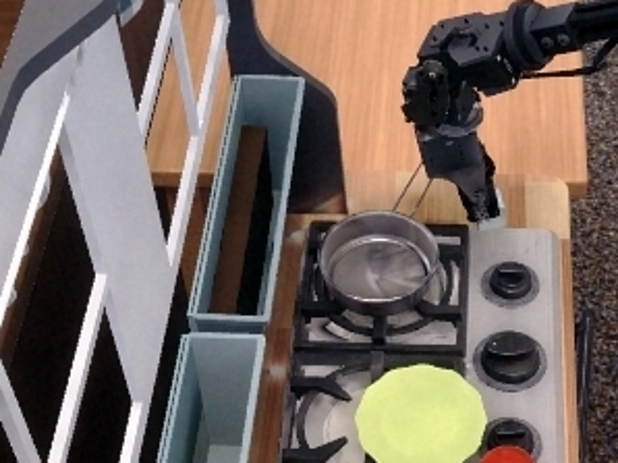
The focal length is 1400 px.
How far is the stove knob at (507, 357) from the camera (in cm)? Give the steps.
True size ≈ 4.7 cm
Opposite edges: (481, 357), (541, 357)
Apparent size = 541 - 481 = 60 px
Distance from the camera = focal length · true size / apparent size = 1400 · 4.7 / 60 = 109.7 cm
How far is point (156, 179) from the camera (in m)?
1.315
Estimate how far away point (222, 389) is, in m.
0.971
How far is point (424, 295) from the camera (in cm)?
112.3
